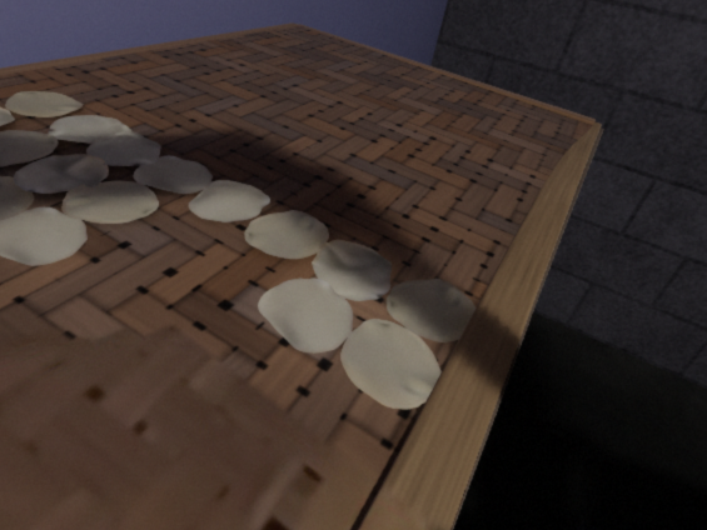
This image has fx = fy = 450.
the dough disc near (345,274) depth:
0.305 m
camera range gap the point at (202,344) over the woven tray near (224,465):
0.047 m
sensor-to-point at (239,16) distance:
0.752 m
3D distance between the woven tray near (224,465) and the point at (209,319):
0.087 m
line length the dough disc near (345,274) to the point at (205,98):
0.310 m
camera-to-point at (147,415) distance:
0.204 m
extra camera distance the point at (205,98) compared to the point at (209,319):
0.238 m
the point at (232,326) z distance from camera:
0.254 m
